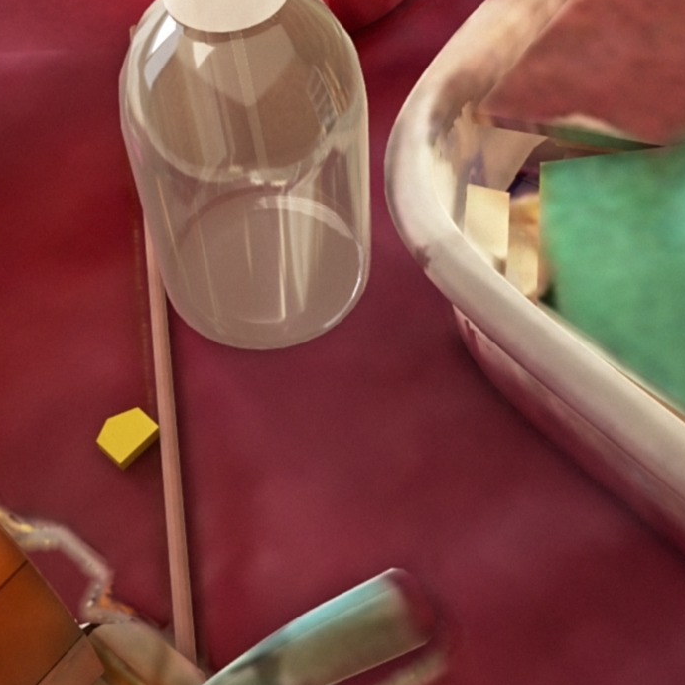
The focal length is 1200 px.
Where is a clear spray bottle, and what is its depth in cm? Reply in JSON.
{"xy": [253, 188], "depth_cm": 26.1}
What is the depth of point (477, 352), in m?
0.302
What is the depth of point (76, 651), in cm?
21.0
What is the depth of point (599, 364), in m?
0.238
